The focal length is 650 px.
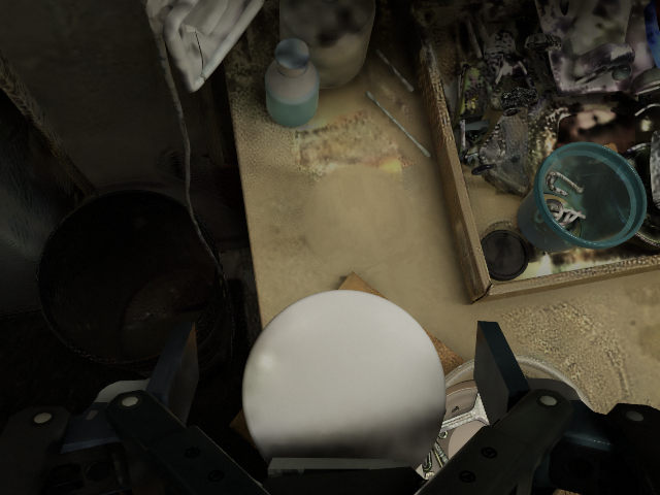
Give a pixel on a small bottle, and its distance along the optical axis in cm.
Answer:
(294, 104), 47.7 cm

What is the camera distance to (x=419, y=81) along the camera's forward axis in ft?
1.724

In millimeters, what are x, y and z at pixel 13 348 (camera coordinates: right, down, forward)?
(-655, 208, 1344)

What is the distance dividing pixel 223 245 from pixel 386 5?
91.0cm

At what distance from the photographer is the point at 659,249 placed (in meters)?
0.494

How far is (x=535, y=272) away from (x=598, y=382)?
92 millimetres

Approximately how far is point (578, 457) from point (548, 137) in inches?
16.10

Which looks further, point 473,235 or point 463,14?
point 463,14

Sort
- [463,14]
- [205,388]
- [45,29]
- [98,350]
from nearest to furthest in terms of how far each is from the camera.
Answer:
[463,14] < [45,29] < [98,350] < [205,388]

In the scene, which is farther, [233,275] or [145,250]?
[233,275]

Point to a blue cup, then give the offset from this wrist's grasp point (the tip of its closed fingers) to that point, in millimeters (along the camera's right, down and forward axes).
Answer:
(620,193), offset (205, -65, 249)

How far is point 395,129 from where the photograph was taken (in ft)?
1.717

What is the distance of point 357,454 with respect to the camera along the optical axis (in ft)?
0.640

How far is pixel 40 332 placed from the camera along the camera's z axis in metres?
1.356

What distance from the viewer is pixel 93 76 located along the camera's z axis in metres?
0.712

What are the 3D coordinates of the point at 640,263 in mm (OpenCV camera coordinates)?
(223, 11, 465)

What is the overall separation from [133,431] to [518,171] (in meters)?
0.416

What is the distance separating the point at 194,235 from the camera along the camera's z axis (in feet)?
3.547

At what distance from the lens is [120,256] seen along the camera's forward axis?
46.79 inches
